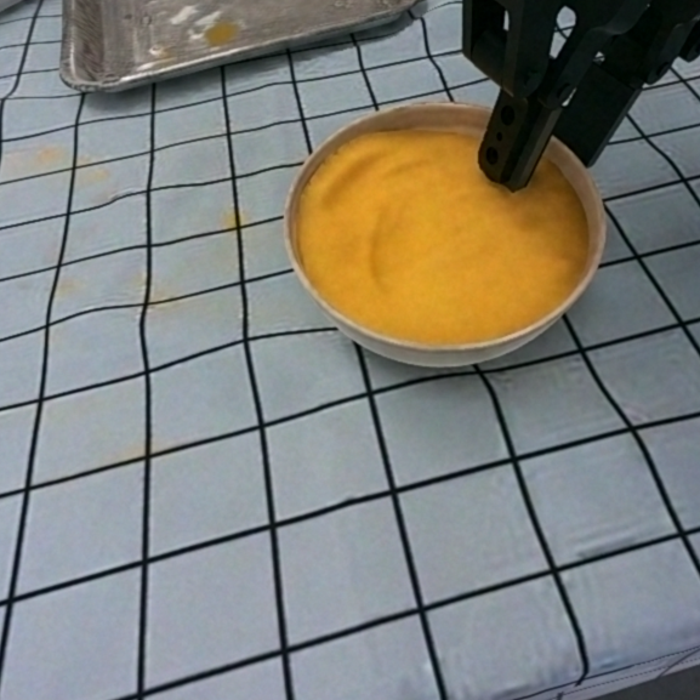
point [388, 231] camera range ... 169 millimeters
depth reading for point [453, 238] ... 157 millimeters
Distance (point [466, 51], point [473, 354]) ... 92 millimeters
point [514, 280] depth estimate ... 143 millimeters
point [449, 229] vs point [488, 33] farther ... point [449, 229]
